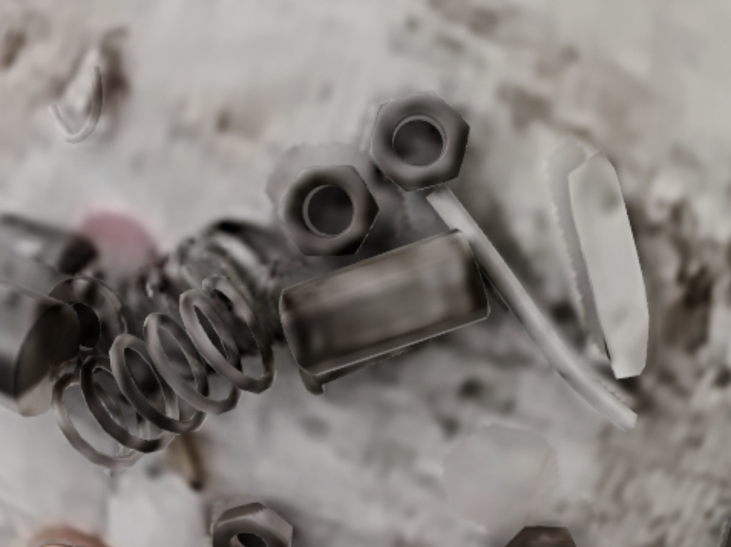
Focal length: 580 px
What's the depth to the hex nut located at column 449, row 169? No need to be exact.
3 in.
Is the breadth of the hex nut located at column 449, row 169 smaller than 1.3 in?
A: No
B: Yes
B
